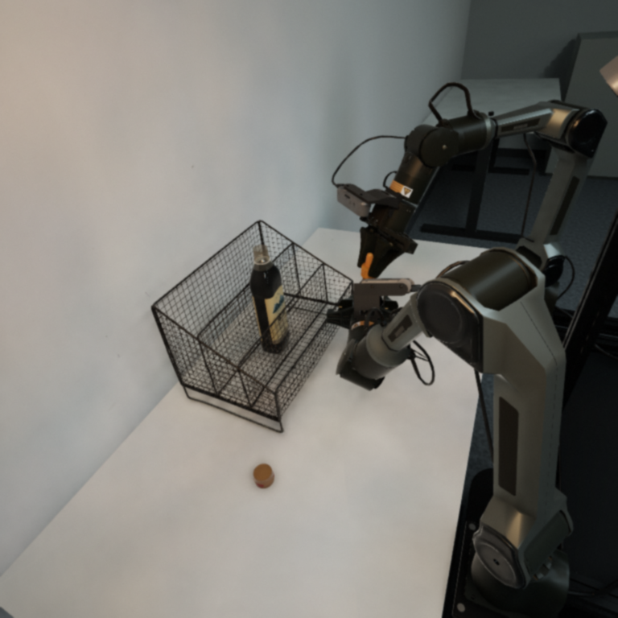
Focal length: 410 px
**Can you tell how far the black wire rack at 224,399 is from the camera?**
I'd say 767 mm.

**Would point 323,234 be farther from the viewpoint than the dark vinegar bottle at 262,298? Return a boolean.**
True

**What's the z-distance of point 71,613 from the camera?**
Looks like 549 mm.

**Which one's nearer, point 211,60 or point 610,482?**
Closer: point 610,482

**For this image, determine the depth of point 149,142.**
Point 149,142 sits about 683 mm away.

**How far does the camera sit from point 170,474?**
That's 703 mm.

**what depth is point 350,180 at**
Maybe 1612 mm.

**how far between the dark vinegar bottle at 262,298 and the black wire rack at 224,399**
approx 203 mm

